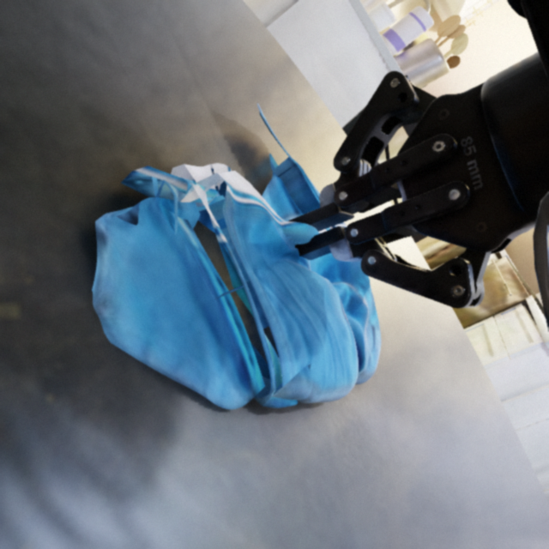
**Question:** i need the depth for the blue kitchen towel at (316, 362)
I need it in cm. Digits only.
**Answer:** 24.8

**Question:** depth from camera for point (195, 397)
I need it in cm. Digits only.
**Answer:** 20.6

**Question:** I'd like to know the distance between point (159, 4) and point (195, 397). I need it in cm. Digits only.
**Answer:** 33.4

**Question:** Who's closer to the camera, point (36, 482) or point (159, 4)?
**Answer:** point (36, 482)

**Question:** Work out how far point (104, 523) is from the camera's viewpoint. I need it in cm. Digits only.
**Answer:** 14.5

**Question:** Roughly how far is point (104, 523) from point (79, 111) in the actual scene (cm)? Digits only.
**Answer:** 17.7

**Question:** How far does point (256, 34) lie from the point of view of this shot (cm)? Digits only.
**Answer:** 66.6

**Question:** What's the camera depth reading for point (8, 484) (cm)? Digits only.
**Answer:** 12.8

